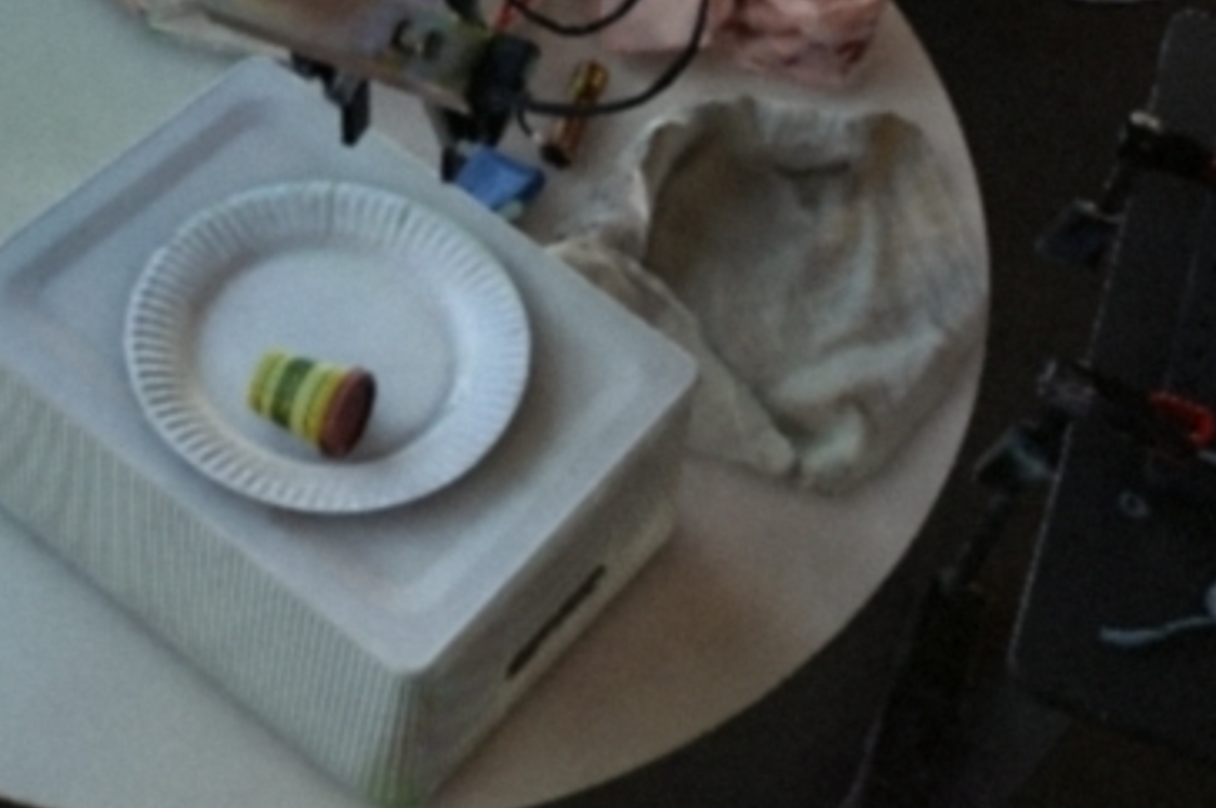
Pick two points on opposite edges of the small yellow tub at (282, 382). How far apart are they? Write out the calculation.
Actual size ≈ 6.8 cm
Opposite edges: (257, 369), (367, 424)
Apparent size = √((367 - 257)² + (424 - 369)²) = 123 px
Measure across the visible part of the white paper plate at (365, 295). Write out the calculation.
Actual size ≈ 22.2 cm
Opposite edges: (124, 345), (526, 345)
Apparent size = 526 - 124 = 402 px
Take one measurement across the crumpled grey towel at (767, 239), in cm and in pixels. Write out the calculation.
Actual size ≈ 27.6 cm
Opposite edges: (676, 107), (908, 443)
Apparent size = √((908 - 676)² + (443 - 107)²) = 408 px
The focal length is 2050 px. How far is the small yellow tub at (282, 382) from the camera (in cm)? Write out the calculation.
Depth = focal length · actual size / apparent size = 2050 · 6.8 / 123 = 113.3 cm
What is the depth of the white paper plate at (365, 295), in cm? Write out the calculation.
Depth = focal length · actual size / apparent size = 2050 · 22.2 / 402 = 113.2 cm
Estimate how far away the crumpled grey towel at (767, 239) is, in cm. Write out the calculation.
Depth = focal length · actual size / apparent size = 2050 · 27.6 / 408 = 138.7 cm
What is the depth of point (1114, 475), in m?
1.24
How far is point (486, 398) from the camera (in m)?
1.13
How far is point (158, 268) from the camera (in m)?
1.14
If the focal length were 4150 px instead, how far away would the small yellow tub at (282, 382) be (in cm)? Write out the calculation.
Depth = focal length · actual size / apparent size = 4150 · 6.8 / 123 = 229.4 cm
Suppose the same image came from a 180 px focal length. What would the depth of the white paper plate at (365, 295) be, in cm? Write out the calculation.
Depth = focal length · actual size / apparent size = 180 · 22.2 / 402 = 9.9 cm
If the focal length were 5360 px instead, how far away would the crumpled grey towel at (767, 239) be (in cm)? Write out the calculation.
Depth = focal length · actual size / apparent size = 5360 · 27.6 / 408 = 362.6 cm
